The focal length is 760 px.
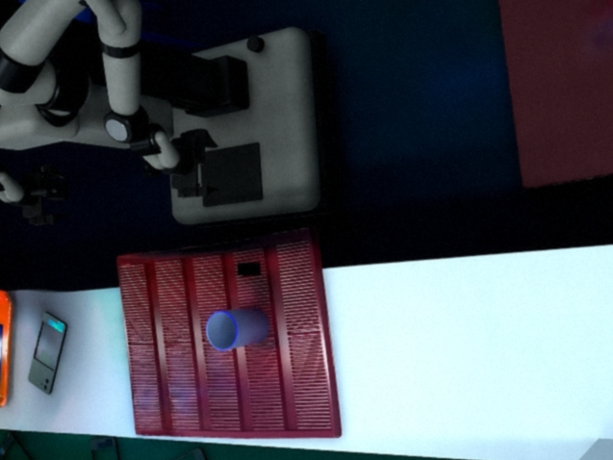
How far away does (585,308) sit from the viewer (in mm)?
1008

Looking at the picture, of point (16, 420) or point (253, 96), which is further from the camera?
point (253, 96)

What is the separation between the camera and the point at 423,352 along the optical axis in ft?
3.720

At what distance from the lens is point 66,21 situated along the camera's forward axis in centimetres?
122.8

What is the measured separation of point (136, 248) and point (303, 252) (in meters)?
1.377

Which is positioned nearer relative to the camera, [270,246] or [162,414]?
[270,246]

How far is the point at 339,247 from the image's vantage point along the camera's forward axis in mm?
2080

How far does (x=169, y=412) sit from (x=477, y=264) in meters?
0.655

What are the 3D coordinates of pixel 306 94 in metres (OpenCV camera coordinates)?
(0.000, -0.344, 1.935)

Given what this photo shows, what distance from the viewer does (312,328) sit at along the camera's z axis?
1.222 meters

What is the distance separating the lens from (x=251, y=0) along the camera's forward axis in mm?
2245

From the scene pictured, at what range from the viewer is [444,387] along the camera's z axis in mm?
1116

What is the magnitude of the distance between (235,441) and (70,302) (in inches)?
18.85

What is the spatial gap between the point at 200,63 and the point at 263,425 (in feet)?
3.207

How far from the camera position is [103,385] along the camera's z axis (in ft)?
4.930

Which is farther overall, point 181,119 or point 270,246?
point 181,119

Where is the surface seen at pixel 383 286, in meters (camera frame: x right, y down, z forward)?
(0.119, 0.087, 1.171)

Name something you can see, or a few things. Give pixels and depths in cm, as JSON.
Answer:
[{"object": "red ribbed panel", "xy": [171, 299], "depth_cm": 138.6}, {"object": "blue-purple cylinder", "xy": [225, 334], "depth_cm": 125.8}, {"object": "orange tray", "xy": [1, 311], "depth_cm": 167.1}]
